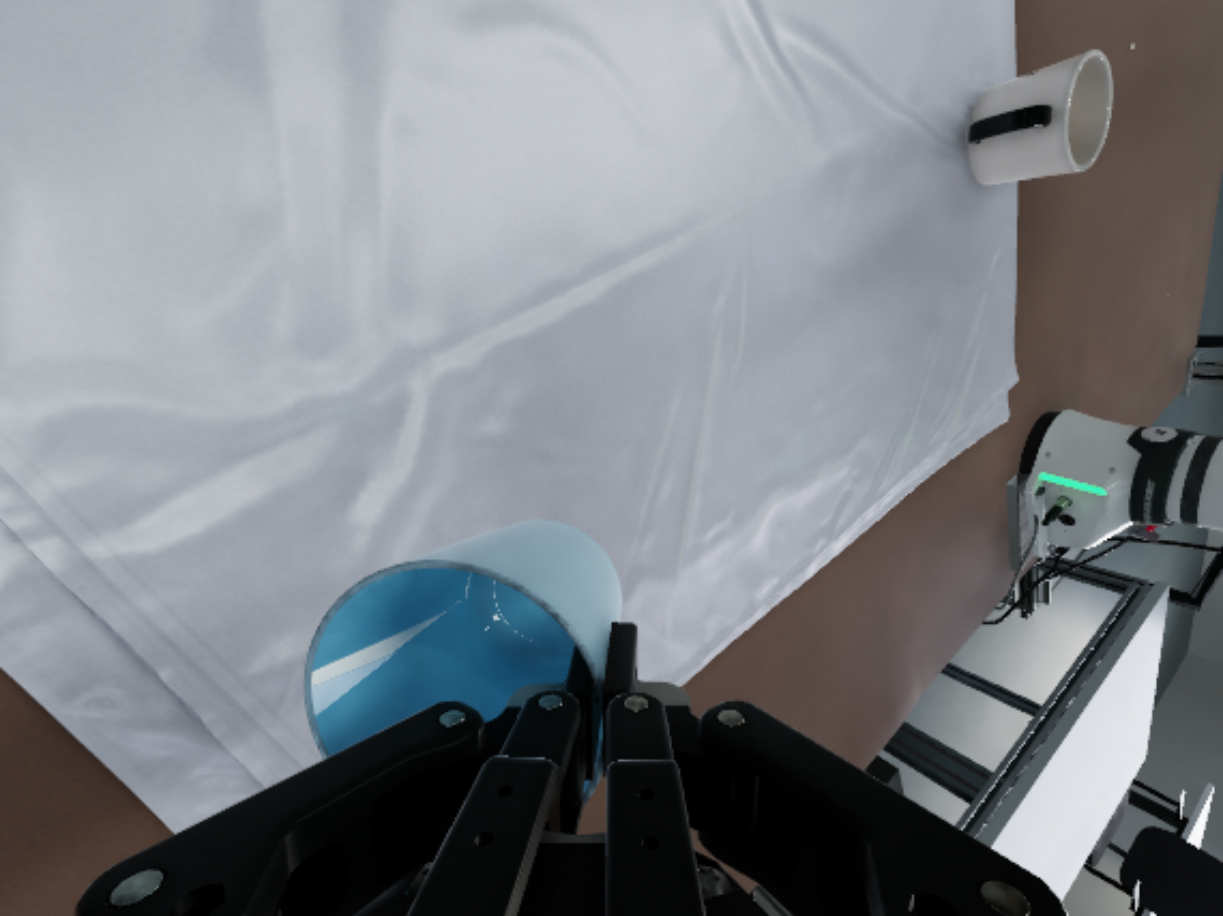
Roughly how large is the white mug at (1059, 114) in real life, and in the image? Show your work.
Real size ≈ 14.2 cm
Edges: (967, 127), (1111, 107)
Apparent size = √((1111 − 967)² + (127 − 107)²) = 145 px
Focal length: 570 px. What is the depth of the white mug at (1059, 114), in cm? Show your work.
Distance from the camera = focal length × real size / apparent size = 570 × 14.2 / 145 = 55.8 cm
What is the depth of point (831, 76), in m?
0.451
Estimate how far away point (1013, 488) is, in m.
0.807
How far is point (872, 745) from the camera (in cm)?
74.1
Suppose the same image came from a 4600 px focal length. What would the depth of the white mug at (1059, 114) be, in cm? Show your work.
Distance from the camera = focal length × real size / apparent size = 4600 × 14.2 / 145 = 450.5 cm
